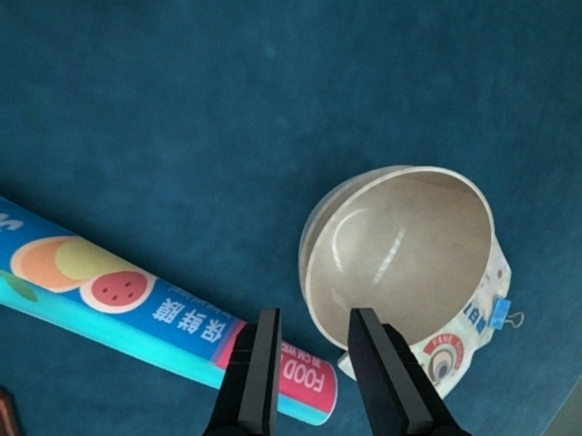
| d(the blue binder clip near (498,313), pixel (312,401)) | 20.7 centimeters |
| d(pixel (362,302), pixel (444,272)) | 6.3 centimeters |
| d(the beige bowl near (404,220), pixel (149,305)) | 18.9 centimeters |
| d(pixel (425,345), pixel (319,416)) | 11.2 centimeters |
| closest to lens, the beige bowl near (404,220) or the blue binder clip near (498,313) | The beige bowl |
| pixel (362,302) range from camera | 17.5 centimeters |
